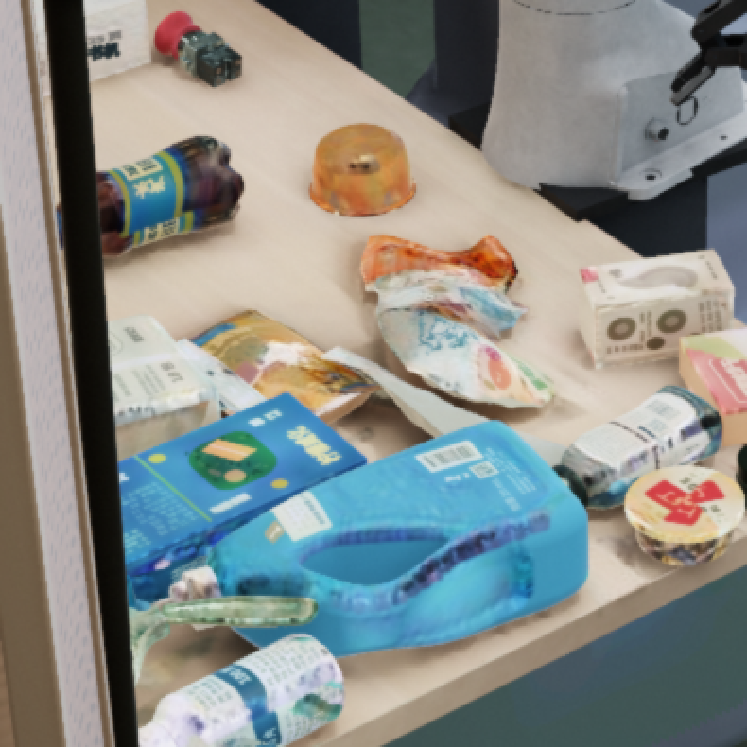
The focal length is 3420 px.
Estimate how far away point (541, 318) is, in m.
2.384
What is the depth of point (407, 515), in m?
2.074
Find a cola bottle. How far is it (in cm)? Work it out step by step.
Location: (191, 180)
Edges: (154, 155), (177, 234)
Size in the image = sqrt((177 - 154)^2 + (234 - 155)^2) = 82 px
True size ≈ 5.9 cm
Depth = focal length * true size / size in the image = 3420 * 5.9 / 82 = 246.1 cm
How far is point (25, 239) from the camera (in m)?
1.290
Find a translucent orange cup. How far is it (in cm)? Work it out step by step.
Location: (367, 176)
Edges: (312, 170), (410, 170)
Size in the image = 410 - 312 = 98 px
True size ≈ 7.1 cm
Depth = focal length * true size / size in the image = 3420 * 7.1 / 98 = 247.8 cm
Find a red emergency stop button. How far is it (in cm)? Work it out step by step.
Location: (188, 36)
Edges: (161, 22), (236, 79)
Size in the image = sqrt((236 - 161)^2 + (79 - 22)^2) = 94 px
True size ≈ 7.5 cm
Depth = focal length * true size / size in the image = 3420 * 7.5 / 94 = 272.9 cm
